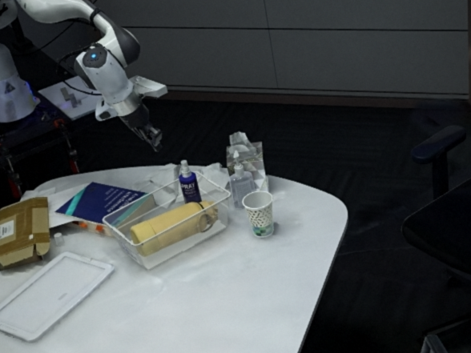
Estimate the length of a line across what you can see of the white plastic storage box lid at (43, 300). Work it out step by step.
Physical span ~ 34.1 cm
Opposite edges: (3, 334), (94, 258)
Apparent span = sqrt((94 - 3)**2 + (334 - 258)**2) = 119 px
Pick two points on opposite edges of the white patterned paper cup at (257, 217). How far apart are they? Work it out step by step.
Physical span ~ 13.1 cm
Opposite edges: (257, 191), (258, 236)
Apparent span = sqrt((258 - 257)**2 + (236 - 191)**2) = 45 px
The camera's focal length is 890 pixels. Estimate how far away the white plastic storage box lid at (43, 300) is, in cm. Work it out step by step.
Depth = focal length * physical span / apparent span = 890 * 34.1 / 119 = 255.0 cm
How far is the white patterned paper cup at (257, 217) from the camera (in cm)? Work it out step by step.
Depth = focal length * physical span / apparent span = 890 * 13.1 / 45 = 259.1 cm
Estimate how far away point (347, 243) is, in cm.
369.3
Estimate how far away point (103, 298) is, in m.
2.43
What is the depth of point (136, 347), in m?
2.25
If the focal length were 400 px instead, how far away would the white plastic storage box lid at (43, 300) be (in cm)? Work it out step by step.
Depth = focal length * physical span / apparent span = 400 * 34.1 / 119 = 114.6 cm
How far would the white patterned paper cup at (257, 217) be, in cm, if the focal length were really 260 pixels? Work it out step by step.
Depth = focal length * physical span / apparent span = 260 * 13.1 / 45 = 75.7 cm
